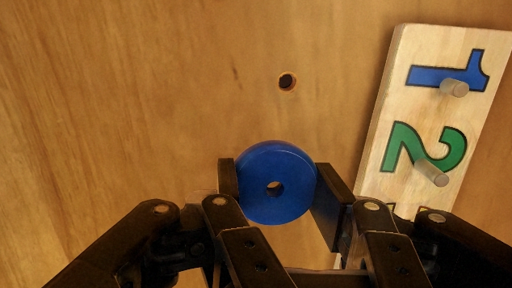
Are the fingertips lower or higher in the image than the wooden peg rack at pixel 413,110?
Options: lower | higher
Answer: lower
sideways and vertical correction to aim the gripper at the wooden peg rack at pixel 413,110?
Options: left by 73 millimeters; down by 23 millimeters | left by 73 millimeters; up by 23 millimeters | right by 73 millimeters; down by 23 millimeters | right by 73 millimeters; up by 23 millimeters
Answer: right by 73 millimeters; up by 23 millimeters
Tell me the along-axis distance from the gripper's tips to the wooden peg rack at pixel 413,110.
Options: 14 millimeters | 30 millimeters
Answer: 30 millimeters
